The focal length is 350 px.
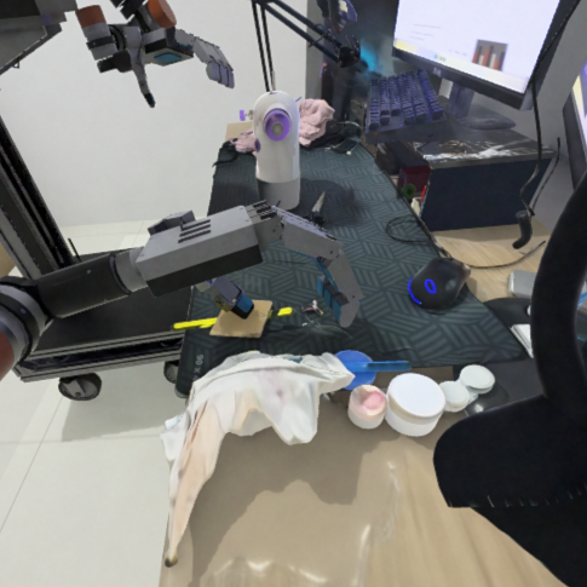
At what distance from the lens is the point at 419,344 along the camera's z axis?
44.2 centimetres

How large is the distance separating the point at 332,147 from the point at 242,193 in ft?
1.196

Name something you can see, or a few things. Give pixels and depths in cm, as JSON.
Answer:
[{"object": "white sewing machine", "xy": [285, 174], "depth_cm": 69.7}, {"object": "black mouse", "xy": [441, 293], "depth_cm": 48.4}, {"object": "black keyboard", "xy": [414, 101], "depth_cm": 72.5}]

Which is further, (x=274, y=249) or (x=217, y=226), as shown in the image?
(x=274, y=249)

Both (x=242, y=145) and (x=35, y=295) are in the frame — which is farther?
(x=242, y=145)

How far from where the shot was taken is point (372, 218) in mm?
709

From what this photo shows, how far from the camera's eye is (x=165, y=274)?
0.318m

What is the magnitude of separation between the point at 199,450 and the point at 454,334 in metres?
0.336

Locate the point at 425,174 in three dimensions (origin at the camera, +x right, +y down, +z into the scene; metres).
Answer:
(0.265, -0.234, 0.779)

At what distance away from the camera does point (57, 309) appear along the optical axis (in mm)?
334

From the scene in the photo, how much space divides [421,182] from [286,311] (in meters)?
0.476

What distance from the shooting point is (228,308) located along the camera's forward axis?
46.0cm

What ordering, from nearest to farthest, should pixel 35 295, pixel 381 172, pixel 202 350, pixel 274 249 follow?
pixel 35 295
pixel 202 350
pixel 274 249
pixel 381 172

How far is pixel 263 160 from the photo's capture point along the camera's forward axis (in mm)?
686

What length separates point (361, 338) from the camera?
1.482 feet

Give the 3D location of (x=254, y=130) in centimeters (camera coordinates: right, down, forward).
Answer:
(-7.4, -29.0, 67.2)

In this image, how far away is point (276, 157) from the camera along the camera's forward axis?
2.222 feet

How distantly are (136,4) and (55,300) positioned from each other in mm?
1170
